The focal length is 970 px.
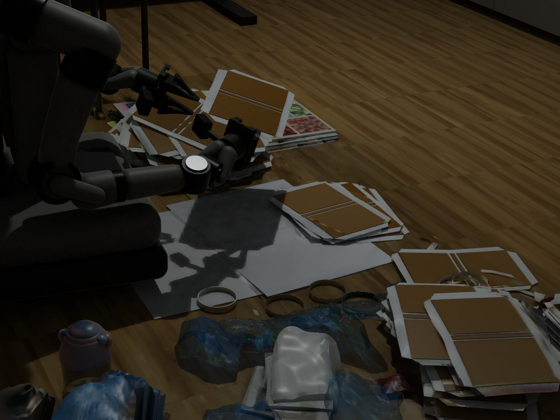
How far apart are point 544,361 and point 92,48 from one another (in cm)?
97.5

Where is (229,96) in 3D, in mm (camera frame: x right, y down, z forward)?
(-116, -264, 2247)

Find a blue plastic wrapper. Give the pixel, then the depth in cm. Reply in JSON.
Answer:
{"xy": [220, 361], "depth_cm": 173.4}

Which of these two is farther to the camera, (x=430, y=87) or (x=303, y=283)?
(x=430, y=87)

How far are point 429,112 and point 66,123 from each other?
4.958 ft

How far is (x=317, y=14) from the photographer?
13.018ft

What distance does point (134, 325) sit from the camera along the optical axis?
6.188 ft

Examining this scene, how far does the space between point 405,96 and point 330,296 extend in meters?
1.273

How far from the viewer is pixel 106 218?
74.20 inches

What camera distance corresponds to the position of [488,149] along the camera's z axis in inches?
108.03

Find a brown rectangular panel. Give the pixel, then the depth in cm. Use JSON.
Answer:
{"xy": [495, 351], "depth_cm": 173.1}

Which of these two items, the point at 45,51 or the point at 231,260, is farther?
the point at 231,260

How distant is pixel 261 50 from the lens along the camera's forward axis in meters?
3.505

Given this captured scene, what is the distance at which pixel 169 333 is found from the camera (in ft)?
6.119

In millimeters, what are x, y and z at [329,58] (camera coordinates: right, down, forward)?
(176, -536, 3442)

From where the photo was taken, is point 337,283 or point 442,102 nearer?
point 337,283

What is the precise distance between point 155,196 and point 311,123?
622 mm

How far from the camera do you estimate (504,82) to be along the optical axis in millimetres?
3274

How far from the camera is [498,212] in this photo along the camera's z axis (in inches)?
93.94
